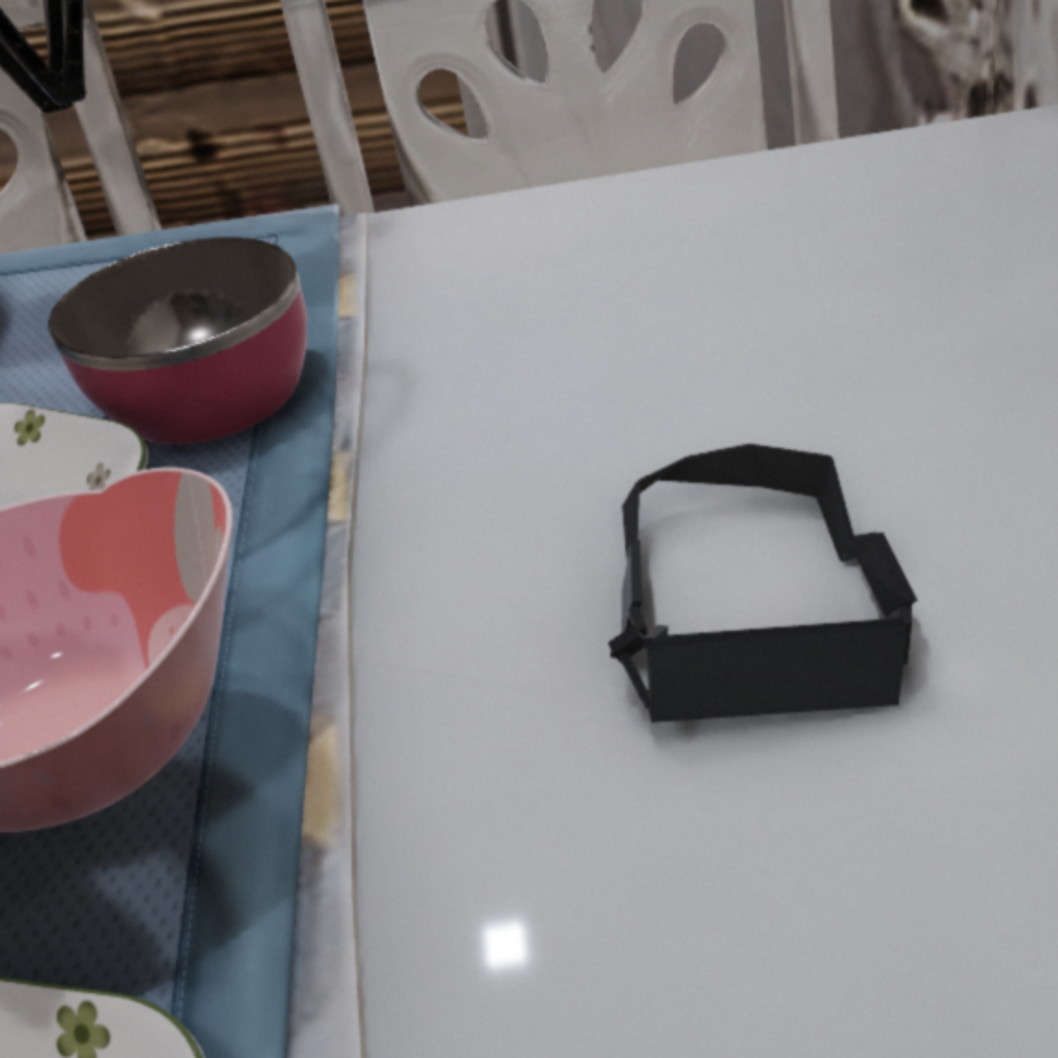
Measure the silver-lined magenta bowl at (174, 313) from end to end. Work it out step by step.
True size ≈ 11.1 cm
Opposite edges: (72, 375), (304, 309)
Size in the image = √((304 - 72)² + (375 - 309)²) = 241 px
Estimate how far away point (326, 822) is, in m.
0.468
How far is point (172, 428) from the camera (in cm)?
63.8
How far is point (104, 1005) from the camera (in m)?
0.377
